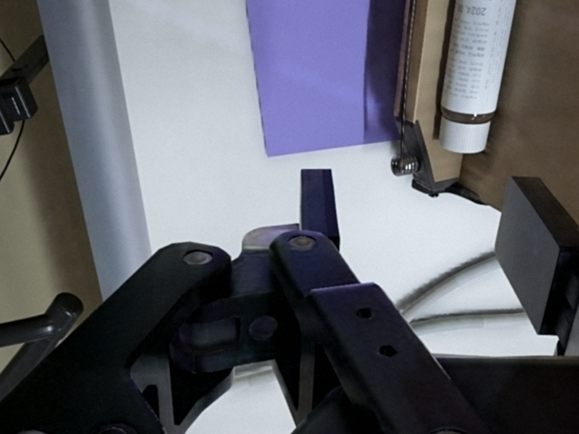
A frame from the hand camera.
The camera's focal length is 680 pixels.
- So is the grey cable seen at (448, 326) left of the fingers, or right of them? Tell me briefly.
- Right, no doubt.
- Verify: TCP axis passes within 3.2 cm of the small bottle seen at (482, 15). True or false?
- False.
- Given the gripper's current pointing direction, how far ahead of the fingertips is the small bottle seen at (482, 15)? Tell me briefly.
- Around 13.5 cm to go.
- The gripper tips — how far from the spot at (66, 296)? Tell me briefly.
- About 30.1 cm straight-line.
